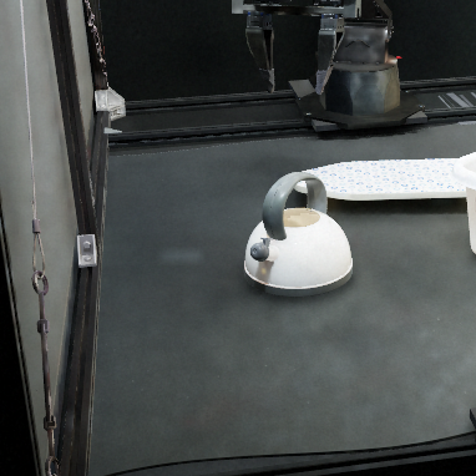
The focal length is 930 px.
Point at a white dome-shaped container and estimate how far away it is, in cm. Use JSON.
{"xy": [302, 262], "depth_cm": 101.0}
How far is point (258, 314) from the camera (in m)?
0.991
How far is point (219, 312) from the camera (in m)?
0.998
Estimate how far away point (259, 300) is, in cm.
101.8
